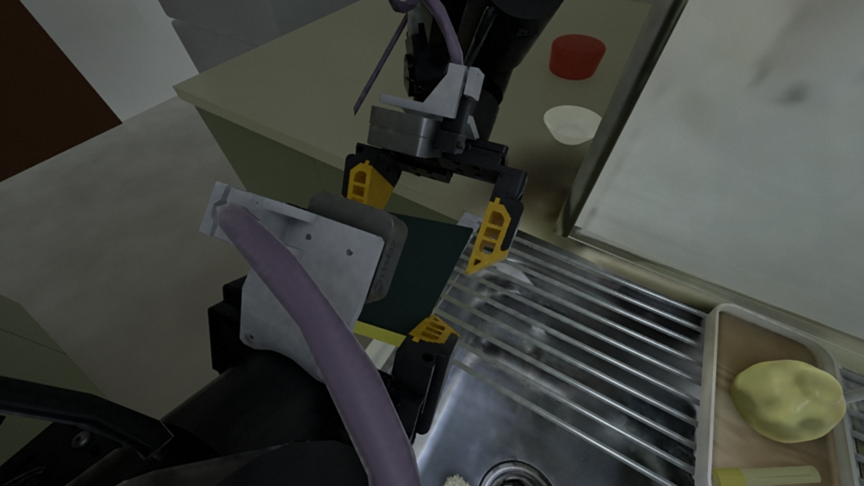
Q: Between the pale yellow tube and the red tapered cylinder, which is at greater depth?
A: red tapered cylinder
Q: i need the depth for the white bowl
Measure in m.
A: 0.574
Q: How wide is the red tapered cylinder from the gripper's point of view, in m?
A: 0.101
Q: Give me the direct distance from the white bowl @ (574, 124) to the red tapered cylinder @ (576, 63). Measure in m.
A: 0.173
